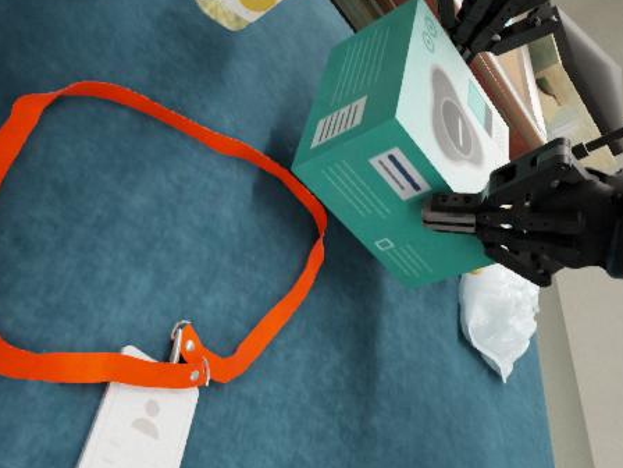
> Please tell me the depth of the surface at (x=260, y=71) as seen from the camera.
The camera is 22.9 in from the surface at (x=260, y=71).
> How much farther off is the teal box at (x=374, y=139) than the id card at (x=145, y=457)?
It's 4.0 in deeper.
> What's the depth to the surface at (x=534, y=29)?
It's 21.0 in away.
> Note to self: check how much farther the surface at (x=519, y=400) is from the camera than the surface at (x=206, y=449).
Close to 16.6 in.
